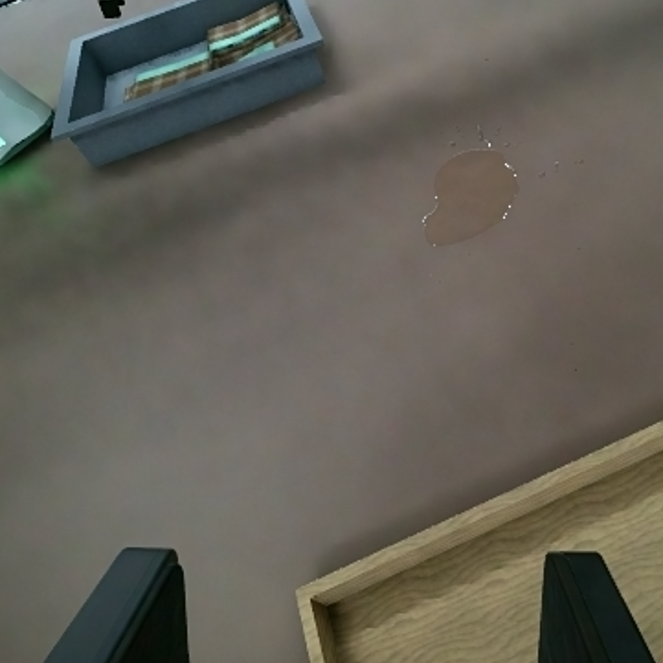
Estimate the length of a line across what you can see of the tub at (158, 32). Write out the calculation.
Real span ≈ 38.1 cm
Edge pixels: (55, 114), (313, 20)
Span in the image = √((313 − 55)² + (114 − 20)²) = 275 px
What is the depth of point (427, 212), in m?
0.589
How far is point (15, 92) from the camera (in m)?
0.823
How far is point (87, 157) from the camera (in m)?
0.767
